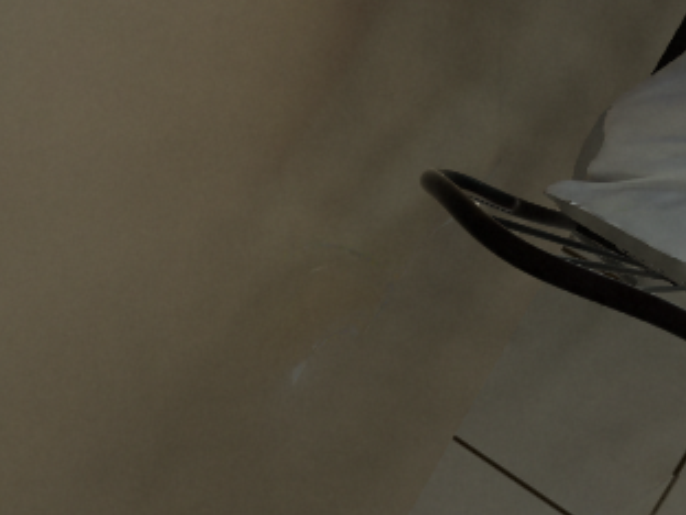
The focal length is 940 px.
Say the depth of the surface at x=317, y=181. Roughly is fine.
1.02 meters
Say the depth of the black metal chair @ x=519, y=256. Roughly is fine.
0.70 meters
Say the depth of the surface at x=36, y=414. Roughly is fine.
0.86 meters
